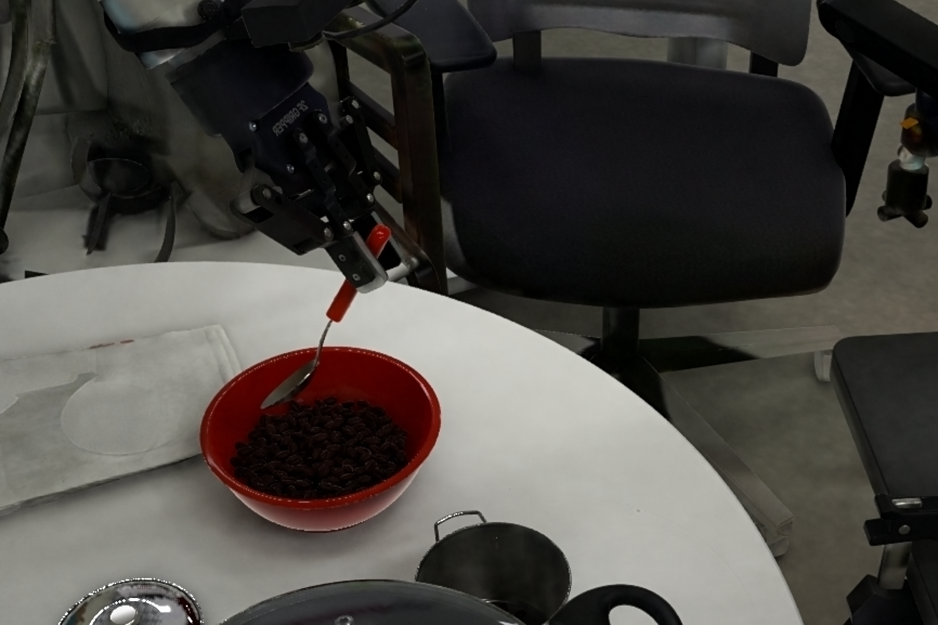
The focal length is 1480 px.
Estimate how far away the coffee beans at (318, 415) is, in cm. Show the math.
Actual size: about 3.3 cm
Edges: (299, 425), (340, 405)
Size in pixels = sqrt((340 - 299)^2 + (425 - 405)^2) = 46 px
Distance from the camera = focal length * actual size / size in pixels = 1480 * 3.3 / 46 = 106.2 cm
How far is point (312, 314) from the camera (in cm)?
119.9
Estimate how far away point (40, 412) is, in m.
1.084
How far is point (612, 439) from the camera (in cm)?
107.8
